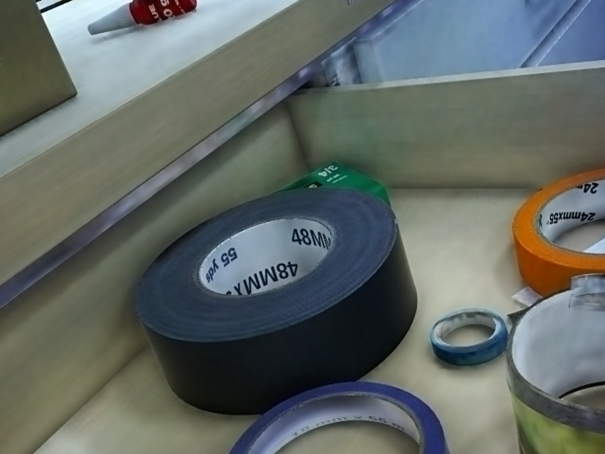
Q: What's the distance from my viewpoint to the spot at (4, 381)?
A: Looks like 37.2 cm.
Q: Report the depth value at the black tape roll @ (330, 267).
A: The depth is 37.0 cm.
Q: Straight-line distance, the black tape roll @ (330, 267) to the small blue tape roll @ (451, 321)?
A: Around 6.8 cm, point to point.
Q: Which sits further from the lens, the spot at (495, 14) or the small blue tape roll @ (451, 321)?
A: The farther one is the spot at (495, 14).
Q: please estimate depth for the spot at (112, 443)
A: 37.3 cm, roughly.
